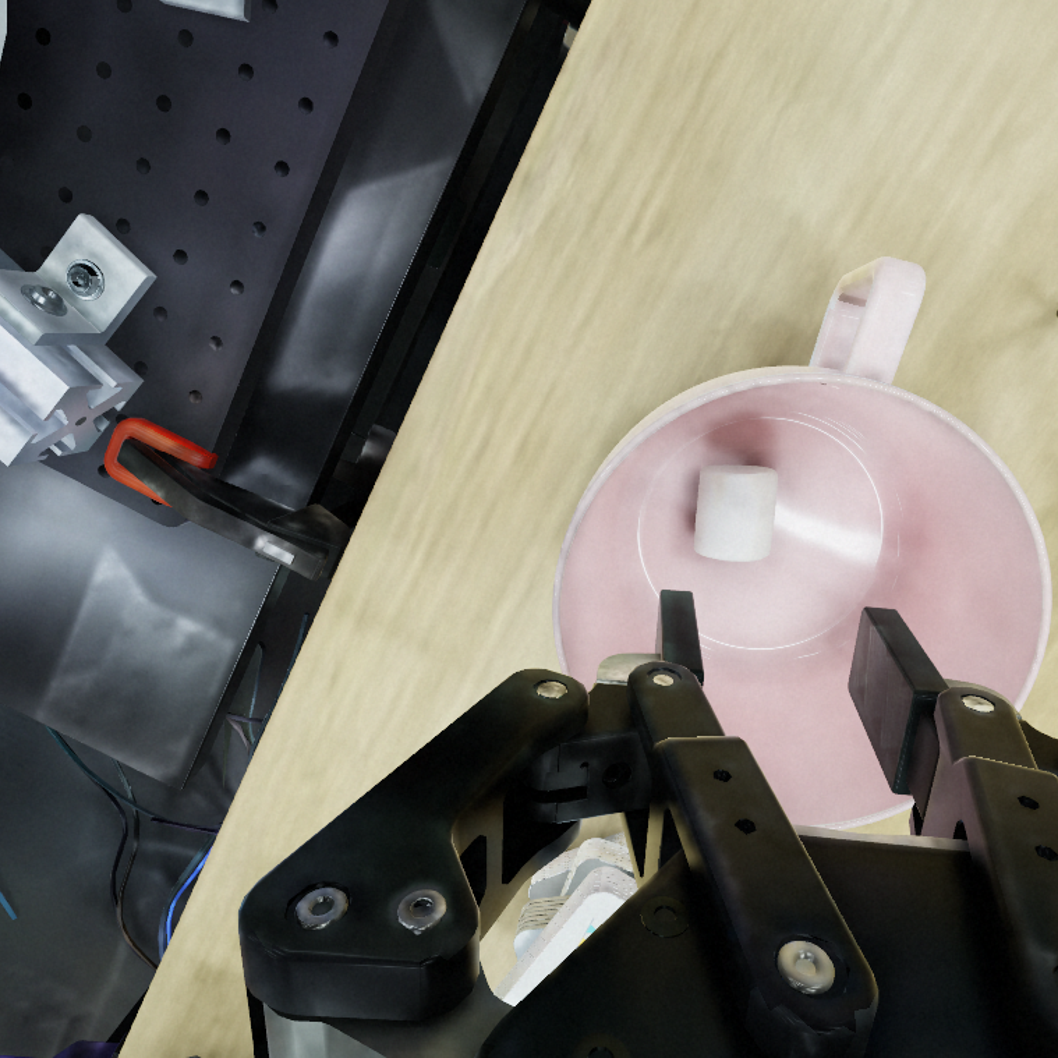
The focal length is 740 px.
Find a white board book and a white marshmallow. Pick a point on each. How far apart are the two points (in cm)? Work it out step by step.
White board book: at (534, 912), depth ≈ 28.7 cm
White marshmallow: at (740, 510), depth ≈ 24.2 cm
Difference in the image plane ≈ 17.0 cm
Depth difference = 28.7 − 24.2 = 4.5 cm
Straight-line distance = √(difference in the image plane² + depth difference²) = √(17.0² + 4.5²) = 17.6 cm
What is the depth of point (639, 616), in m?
0.274
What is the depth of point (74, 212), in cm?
30.0
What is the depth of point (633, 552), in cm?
27.4
